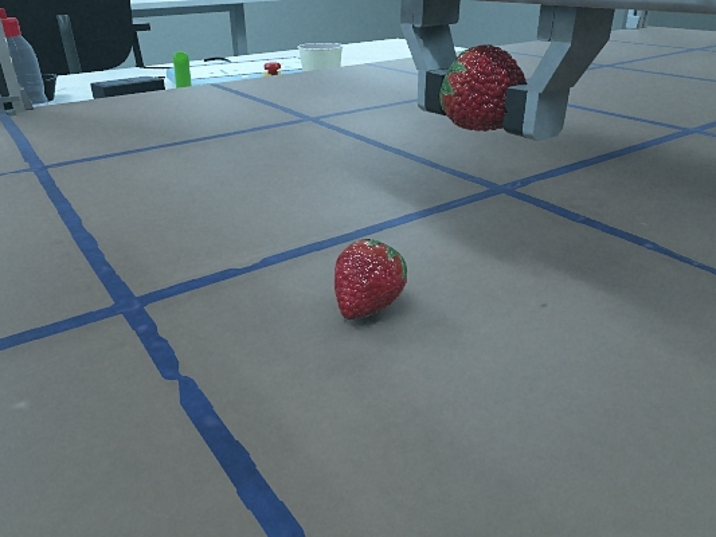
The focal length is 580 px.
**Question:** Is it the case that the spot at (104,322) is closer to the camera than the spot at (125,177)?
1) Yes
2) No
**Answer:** 1

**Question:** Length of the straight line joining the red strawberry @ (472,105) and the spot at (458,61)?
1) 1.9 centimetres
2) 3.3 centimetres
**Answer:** 1

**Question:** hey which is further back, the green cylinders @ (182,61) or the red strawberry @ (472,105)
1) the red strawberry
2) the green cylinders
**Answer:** 2

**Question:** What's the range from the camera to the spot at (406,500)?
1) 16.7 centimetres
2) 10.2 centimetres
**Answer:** 1

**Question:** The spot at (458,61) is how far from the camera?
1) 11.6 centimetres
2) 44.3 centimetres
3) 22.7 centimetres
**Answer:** 3

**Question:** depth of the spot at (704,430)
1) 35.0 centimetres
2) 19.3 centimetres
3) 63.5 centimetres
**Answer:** 2

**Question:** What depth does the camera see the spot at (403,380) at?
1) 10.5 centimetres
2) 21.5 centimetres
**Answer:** 2

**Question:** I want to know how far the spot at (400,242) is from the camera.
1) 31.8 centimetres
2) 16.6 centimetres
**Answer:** 1

